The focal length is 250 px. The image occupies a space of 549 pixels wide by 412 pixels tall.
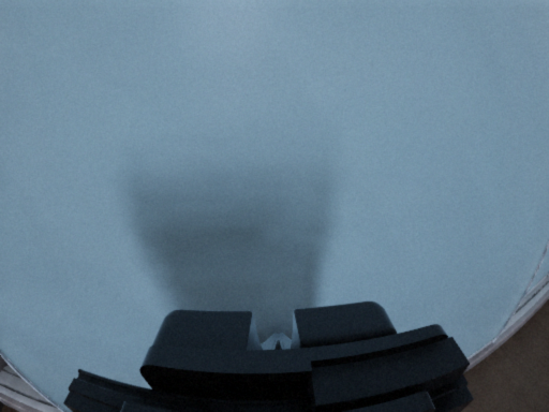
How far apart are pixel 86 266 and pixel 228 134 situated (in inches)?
4.08

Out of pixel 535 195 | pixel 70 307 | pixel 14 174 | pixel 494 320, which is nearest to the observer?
pixel 14 174

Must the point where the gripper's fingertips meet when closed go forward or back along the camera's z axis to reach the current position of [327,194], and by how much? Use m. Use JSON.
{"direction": "back", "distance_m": 0.033}

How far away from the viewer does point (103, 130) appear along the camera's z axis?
0.083 metres

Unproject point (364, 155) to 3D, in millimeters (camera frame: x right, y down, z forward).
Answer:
(41, -23, 107)

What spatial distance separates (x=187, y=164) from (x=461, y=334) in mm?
359

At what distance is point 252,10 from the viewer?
0.075m

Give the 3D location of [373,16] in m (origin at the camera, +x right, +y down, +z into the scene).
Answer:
(0.044, -0.085, 0.082)

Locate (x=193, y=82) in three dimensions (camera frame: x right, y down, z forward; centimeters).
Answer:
(-3.1, -4.7, 8.3)

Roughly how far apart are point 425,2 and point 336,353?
0.500 ft

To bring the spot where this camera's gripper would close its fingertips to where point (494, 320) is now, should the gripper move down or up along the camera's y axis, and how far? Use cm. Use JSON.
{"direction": "down", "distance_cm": 9.8}

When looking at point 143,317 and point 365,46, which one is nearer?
point 365,46

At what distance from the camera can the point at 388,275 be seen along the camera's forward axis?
5.59 inches

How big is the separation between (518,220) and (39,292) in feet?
1.338

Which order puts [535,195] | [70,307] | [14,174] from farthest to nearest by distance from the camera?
1. [535,195]
2. [70,307]
3. [14,174]

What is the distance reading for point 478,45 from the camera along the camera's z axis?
0.092m

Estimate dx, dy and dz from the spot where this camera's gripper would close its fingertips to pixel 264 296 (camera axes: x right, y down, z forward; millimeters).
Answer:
(-8, -36, -16)

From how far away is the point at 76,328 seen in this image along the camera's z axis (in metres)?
0.119

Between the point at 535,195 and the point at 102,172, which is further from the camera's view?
the point at 535,195

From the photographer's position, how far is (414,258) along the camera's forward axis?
14.1cm

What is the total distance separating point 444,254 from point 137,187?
194 millimetres

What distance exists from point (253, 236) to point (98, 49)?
10.9cm

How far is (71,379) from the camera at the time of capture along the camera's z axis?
14.4 cm

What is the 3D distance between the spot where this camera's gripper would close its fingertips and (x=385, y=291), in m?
0.077

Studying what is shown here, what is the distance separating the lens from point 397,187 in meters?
0.117

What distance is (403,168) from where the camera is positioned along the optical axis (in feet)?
0.374

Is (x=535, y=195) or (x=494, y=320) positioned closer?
(x=535, y=195)
